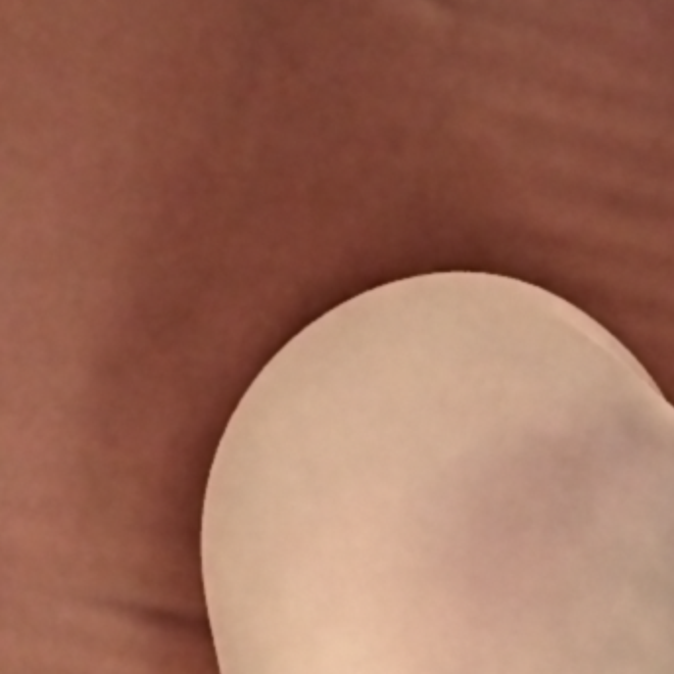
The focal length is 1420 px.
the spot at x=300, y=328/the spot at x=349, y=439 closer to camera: The spot at x=349, y=439
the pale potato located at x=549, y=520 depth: 10.2cm
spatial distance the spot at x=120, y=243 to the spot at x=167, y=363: 1.2cm
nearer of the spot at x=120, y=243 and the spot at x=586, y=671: The spot at x=586, y=671
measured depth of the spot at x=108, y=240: 13.3cm
